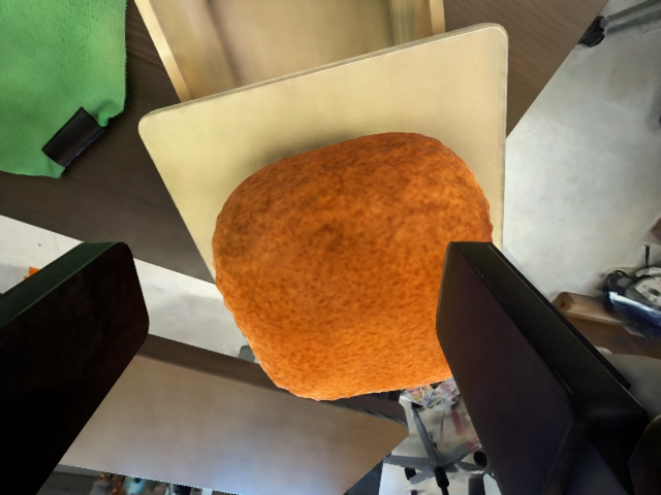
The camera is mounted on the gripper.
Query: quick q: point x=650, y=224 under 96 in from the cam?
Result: Yes.
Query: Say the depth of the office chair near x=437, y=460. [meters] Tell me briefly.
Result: Measured from the camera, the office chair near x=437, y=460 is 1.680 m away.
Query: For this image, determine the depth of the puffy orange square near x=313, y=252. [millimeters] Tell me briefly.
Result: In this image, the depth of the puffy orange square near x=313, y=252 is roughly 101 mm.
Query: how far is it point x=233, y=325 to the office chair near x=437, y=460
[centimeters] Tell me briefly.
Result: The Euclidean distance from point x=233, y=325 to the office chair near x=437, y=460 measures 118.1 cm.
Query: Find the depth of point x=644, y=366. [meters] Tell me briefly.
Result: Looking through the camera, point x=644, y=366 is about 0.038 m away.
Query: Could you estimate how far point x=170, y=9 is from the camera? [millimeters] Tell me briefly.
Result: Looking through the camera, point x=170, y=9 is about 150 mm away.
